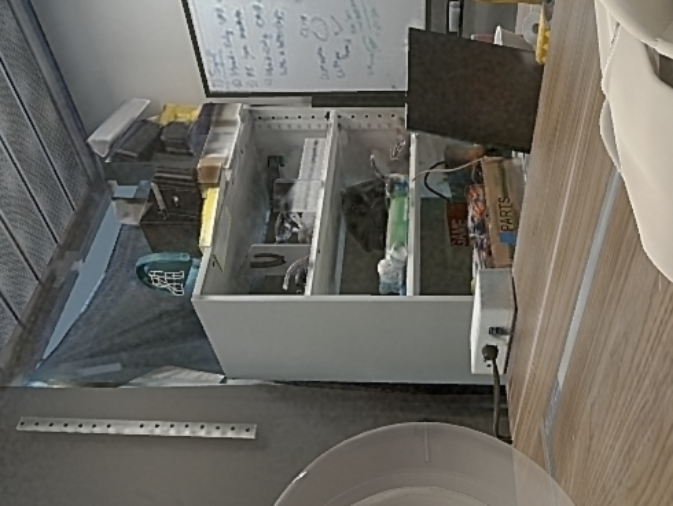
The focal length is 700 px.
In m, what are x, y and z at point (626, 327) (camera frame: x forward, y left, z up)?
(0.400, -0.174, -0.045)

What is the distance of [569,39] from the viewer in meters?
0.57

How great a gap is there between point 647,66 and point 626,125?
0.03 meters

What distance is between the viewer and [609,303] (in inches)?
17.25

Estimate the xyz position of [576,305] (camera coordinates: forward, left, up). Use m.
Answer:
(0.528, -0.188, -0.042)

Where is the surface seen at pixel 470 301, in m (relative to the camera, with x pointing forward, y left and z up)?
(1.990, -0.395, -0.145)

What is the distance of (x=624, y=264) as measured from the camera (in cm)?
40.8

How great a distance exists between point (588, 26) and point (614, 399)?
0.27 meters

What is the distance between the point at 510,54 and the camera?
42.87 inches

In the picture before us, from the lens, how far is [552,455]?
60.8 centimetres

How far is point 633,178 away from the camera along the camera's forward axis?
252 mm

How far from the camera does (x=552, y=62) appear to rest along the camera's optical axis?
0.64m

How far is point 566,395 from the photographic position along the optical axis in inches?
21.92

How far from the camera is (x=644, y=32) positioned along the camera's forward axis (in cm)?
19.7
